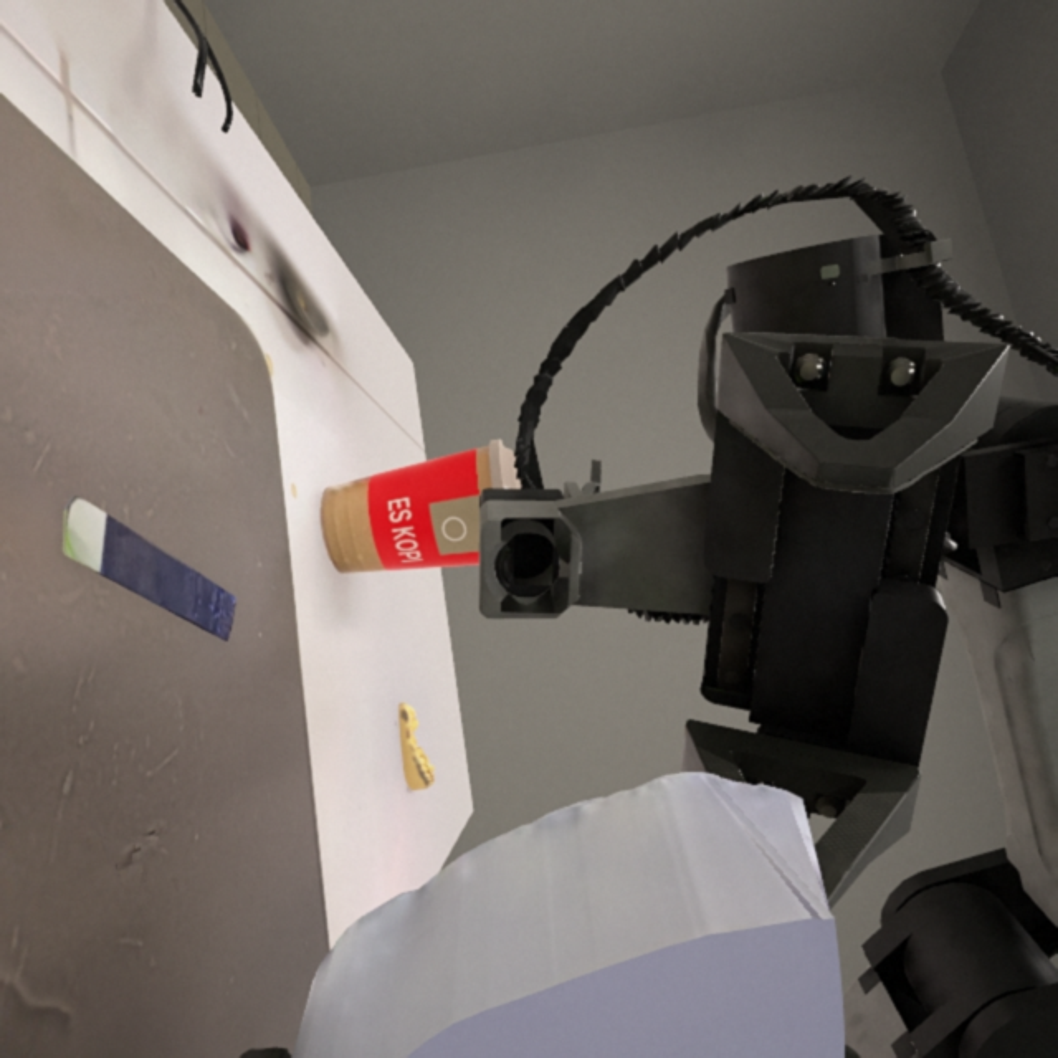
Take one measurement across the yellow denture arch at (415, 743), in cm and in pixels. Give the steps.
Real size: about 6.6 cm
Opposite edges: (411, 705), (421, 789)
Size in pixels = sqrt((421 - 411)^2 + (789 - 705)^2) = 85 px
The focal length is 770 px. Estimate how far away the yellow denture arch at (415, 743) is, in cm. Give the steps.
Depth = focal length * real size / size in pixels = 770 * 6.6 / 85 = 59.8 cm
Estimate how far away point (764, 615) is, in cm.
23.5
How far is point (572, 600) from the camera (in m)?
0.238
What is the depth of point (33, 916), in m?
0.204
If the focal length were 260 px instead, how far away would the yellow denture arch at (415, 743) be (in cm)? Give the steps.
Depth = focal length * real size / size in pixels = 260 * 6.6 / 85 = 20.2 cm
